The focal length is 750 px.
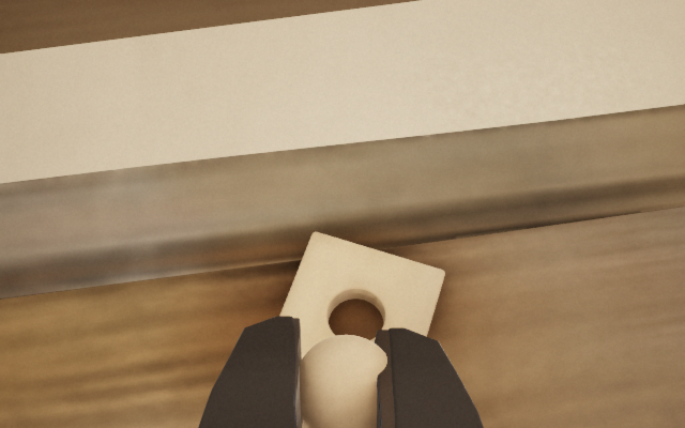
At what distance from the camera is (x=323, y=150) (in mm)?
266

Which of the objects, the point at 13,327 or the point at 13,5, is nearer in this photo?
the point at 13,5

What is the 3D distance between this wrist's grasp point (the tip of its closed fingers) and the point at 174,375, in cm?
8.7

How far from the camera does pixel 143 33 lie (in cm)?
13.4

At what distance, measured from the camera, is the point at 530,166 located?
26.2 cm

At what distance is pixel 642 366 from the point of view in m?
0.23

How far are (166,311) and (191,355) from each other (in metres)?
0.02

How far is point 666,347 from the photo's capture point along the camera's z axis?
0.748 feet

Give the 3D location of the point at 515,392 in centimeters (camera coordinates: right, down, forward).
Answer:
(5.1, 5.3, 22.2)

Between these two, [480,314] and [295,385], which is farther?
[480,314]

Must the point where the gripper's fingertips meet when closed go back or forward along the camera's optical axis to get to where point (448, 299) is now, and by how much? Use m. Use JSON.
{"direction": "forward", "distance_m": 0.080}

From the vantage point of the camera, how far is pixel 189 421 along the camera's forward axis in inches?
8.62

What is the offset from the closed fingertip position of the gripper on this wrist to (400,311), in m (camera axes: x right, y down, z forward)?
(0.017, -0.006, 0.068)

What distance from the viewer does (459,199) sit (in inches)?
10.08

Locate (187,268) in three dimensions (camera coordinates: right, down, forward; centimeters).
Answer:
(-5.1, 1.8, 24.5)

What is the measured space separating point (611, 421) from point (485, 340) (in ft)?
0.14

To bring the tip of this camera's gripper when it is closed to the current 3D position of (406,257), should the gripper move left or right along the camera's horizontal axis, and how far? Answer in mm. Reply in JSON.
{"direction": "right", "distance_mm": 20}

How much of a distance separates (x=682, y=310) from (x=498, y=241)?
0.06 m

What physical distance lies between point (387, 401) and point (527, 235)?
13.1 centimetres

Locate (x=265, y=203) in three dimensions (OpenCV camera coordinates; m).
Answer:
(-0.026, -0.003, 0.256)

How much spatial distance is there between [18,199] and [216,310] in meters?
0.08

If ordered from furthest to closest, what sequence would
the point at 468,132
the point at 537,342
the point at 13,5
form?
1. the point at 468,132
2. the point at 537,342
3. the point at 13,5

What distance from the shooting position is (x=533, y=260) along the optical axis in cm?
24.2

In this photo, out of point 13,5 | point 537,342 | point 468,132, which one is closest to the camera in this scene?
point 13,5

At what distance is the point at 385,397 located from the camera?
13.0 centimetres

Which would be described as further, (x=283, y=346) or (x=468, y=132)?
(x=468, y=132)

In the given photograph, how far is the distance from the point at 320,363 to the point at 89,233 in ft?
0.46
